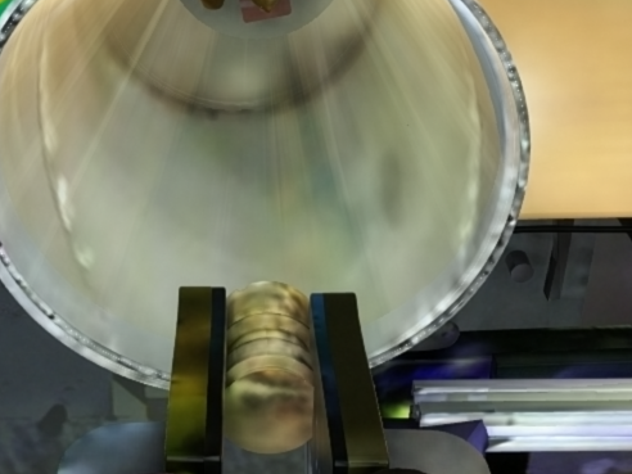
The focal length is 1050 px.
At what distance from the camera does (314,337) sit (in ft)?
0.456

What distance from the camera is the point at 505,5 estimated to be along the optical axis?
0.298m

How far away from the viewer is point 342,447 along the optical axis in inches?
4.69

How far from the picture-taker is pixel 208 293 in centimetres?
14.4

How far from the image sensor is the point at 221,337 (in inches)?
5.32

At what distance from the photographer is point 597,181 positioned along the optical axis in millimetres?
330

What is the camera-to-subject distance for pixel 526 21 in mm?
301

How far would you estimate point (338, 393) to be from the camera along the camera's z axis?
128 millimetres
